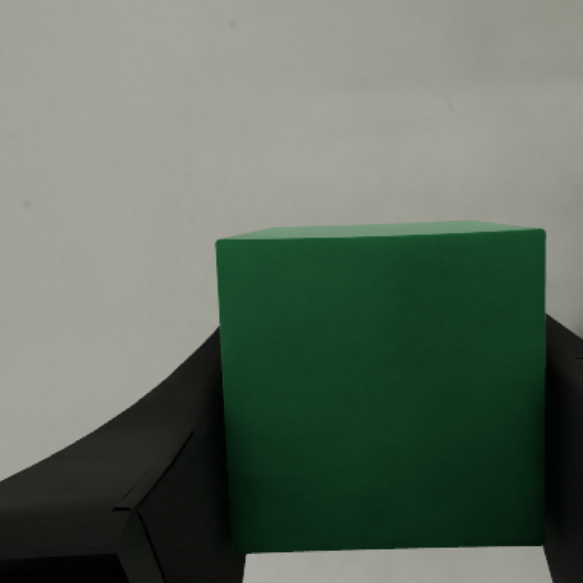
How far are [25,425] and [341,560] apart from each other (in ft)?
0.545

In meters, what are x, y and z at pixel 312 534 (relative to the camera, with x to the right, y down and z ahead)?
(0.004, 0.038, 0.083)

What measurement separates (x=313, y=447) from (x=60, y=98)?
0.755 feet

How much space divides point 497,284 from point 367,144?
17.4 centimetres

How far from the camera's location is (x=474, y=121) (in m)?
0.226

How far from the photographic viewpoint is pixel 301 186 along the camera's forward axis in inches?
9.43

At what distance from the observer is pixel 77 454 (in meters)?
0.071

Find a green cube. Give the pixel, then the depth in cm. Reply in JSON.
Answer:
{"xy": [338, 359], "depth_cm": 7.8}

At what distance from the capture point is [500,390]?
76mm

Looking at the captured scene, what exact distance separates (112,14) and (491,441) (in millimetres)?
250

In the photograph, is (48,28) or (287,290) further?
(48,28)

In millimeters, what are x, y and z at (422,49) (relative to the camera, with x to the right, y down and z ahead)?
(62, -114, 225)

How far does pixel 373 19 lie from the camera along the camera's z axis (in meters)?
0.226

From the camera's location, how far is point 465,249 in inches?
2.87

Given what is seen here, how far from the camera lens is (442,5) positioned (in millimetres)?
221

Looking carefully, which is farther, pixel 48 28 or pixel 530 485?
pixel 48 28

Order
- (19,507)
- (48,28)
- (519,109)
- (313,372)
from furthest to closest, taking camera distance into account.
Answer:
(48,28) → (519,109) → (313,372) → (19,507)

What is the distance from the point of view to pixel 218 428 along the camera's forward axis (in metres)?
0.085
